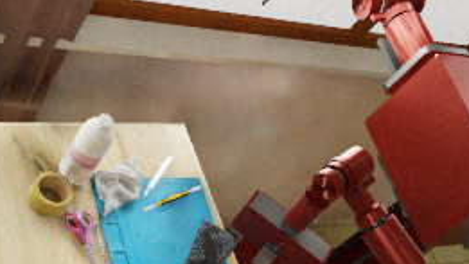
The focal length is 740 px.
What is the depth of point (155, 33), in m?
1.584
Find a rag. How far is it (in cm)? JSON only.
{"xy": [115, 193], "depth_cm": 136.0}
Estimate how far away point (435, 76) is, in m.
1.422
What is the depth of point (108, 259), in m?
1.298
